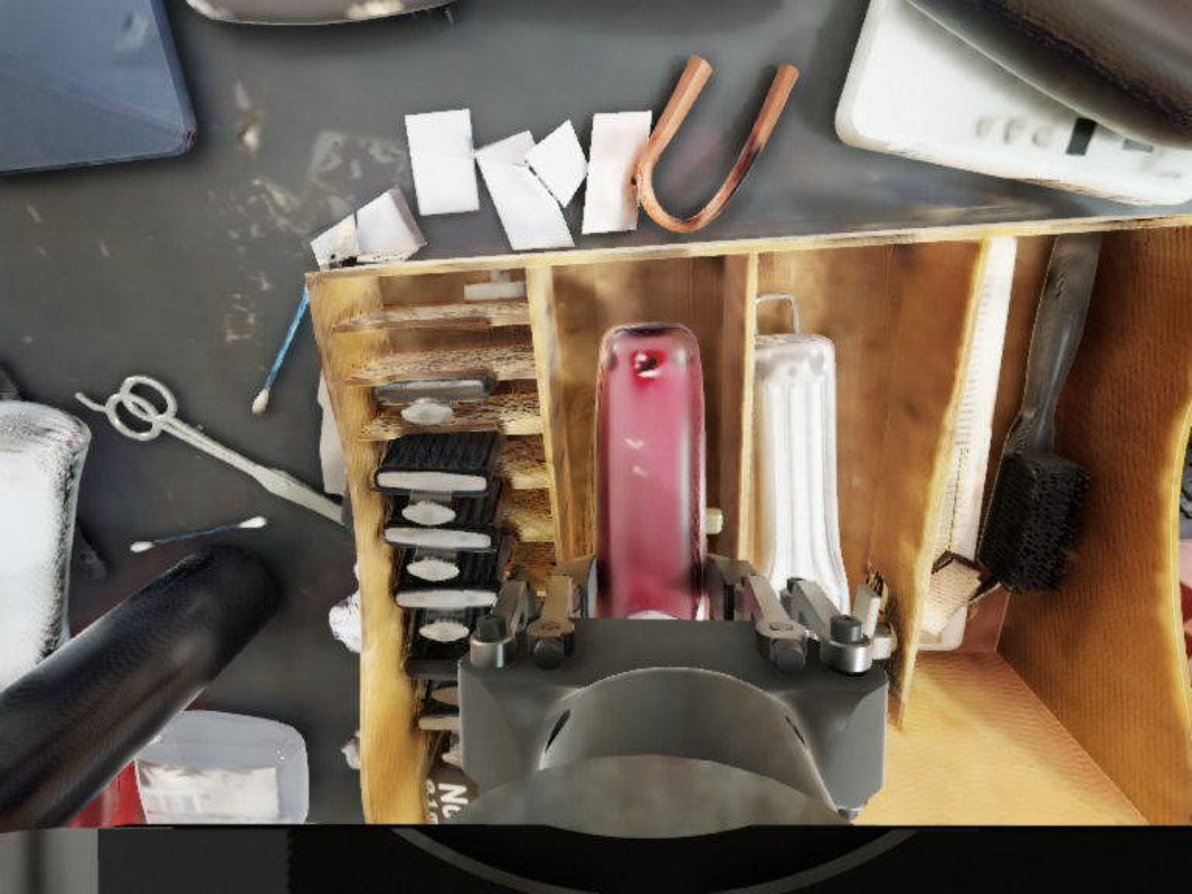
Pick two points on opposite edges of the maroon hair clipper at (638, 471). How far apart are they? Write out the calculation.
True size ~ 4.0 cm
Edge pixels: (594, 471), (704, 471)
Apparent size = 704 - 594 = 110 px
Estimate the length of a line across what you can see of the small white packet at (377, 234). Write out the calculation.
True size ~ 2.9 cm
Edge pixels: (358, 244), (414, 216)
Apparent size = sqrt((414 - 358)**2 + (244 - 216)**2) = 63 px
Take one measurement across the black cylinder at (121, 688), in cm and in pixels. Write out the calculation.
True size ~ 5.6 cm
Edge pixels: (73, 638), (162, 730)
Apparent size = sqrt((162 - 73)**2 + (730 - 638)**2) = 128 px
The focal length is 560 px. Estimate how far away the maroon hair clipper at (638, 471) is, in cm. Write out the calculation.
Distance = focal length * true size / apparent size = 560 * 4.0 / 110 = 20.4 cm
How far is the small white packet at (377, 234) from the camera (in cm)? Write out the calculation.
Distance = focal length * true size / apparent size = 560 * 2.9 / 63 = 25.8 cm
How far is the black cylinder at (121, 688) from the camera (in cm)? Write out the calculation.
Distance = focal length * true size / apparent size = 560 * 5.6 / 128 = 24.5 cm
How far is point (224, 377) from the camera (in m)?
0.278
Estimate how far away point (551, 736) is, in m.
0.099
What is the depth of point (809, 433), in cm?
23.1
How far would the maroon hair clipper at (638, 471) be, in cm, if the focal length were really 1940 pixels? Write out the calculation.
Distance = focal length * true size / apparent size = 1940 * 4.0 / 110 = 70.5 cm
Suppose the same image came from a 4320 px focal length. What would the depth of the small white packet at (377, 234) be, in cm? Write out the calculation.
Distance = focal length * true size / apparent size = 4320 * 2.9 / 63 = 198.9 cm
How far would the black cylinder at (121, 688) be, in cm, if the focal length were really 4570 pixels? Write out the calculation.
Distance = focal length * true size / apparent size = 4570 * 5.6 / 128 = 199.9 cm
